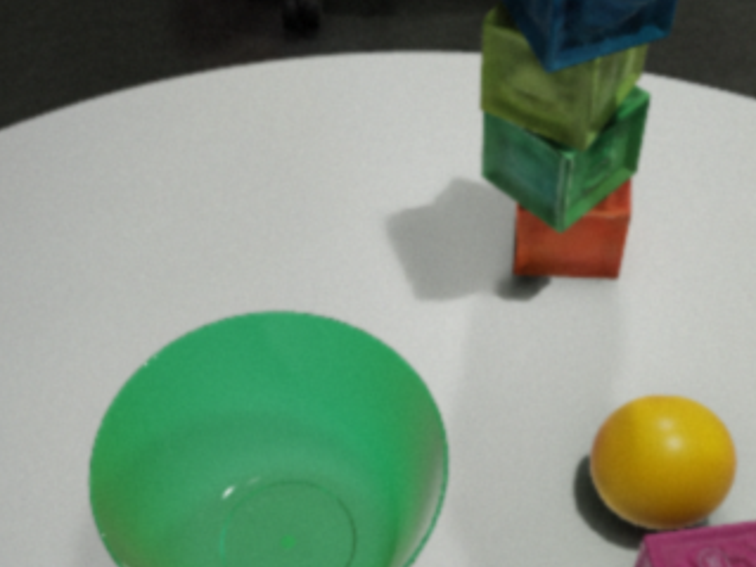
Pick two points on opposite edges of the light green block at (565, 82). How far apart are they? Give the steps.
Actual size ≈ 6.9 cm
Opposite edges: (481, 58), (622, 99)
Size in pixels = √((622 - 481)² + (99 - 58)²) = 147 px
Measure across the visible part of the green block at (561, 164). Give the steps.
Actual size ≈ 7.3 cm
Opposite edges: (486, 178), (639, 151)
Size in pixels = √((639 - 486)² + (178 - 151)²) = 155 px
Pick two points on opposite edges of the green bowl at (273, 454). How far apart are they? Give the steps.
Actual size ≈ 15.0 cm
Opposite edges: (123, 385), (416, 561)
Size in pixels = √((416 - 123)² + (561 - 385)²) = 342 px
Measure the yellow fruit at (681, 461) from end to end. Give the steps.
Actual size ≈ 6.1 cm
Opposite edges: (590, 461), (737, 461)
Size in pixels = 737 - 590 = 147 px
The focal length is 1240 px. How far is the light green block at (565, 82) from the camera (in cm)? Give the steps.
Distance = focal length × actual size / size in pixels = 1240 × 6.9 / 147 = 58.2 cm
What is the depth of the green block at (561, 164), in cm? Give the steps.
Distance = focal length × actual size / size in pixels = 1240 × 7.3 / 155 = 58.4 cm
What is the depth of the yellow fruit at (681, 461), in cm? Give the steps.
Distance = focal length × actual size / size in pixels = 1240 × 6.1 / 147 = 51.5 cm
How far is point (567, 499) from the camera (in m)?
0.581
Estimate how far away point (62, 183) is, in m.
0.732
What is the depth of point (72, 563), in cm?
60.0
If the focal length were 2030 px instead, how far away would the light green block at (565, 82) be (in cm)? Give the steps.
Distance = focal length × actual size / size in pixels = 2030 × 6.9 / 147 = 95.3 cm
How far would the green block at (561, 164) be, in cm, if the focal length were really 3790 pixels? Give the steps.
Distance = focal length × actual size / size in pixels = 3790 × 7.3 / 155 = 178.5 cm
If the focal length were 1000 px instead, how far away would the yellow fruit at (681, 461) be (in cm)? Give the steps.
Distance = focal length × actual size / size in pixels = 1000 × 6.1 / 147 = 41.5 cm
